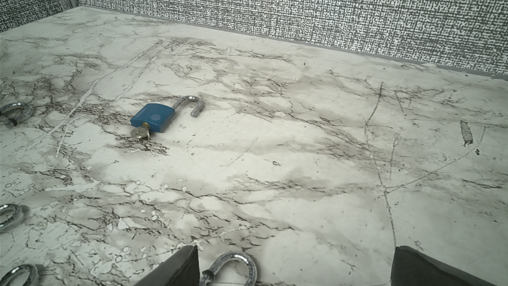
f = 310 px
Should the end effector go left or right so it's aligned with the silver key? Reply in plain English. Answer: To grasp the silver key, the jaws have to slide left.
Advance the TCP 20 centimeters along its approach direction: would it remain short of the surface at (278, 239)? Yes or no? Answer: no
How far do the arm's fingertips sit from the blue padlock @ (153, 113)? Give it in cm. No need to be exact. Reply in plain English. Answer: From the end effector fingertips to the blue padlock @ (153, 113) it is 29 centimeters.
On which side, left or right, of the fingers is the surface at (94, 281)? Reply in plain English. Answer: To line up with the surface at (94, 281), the gripper must shift left.
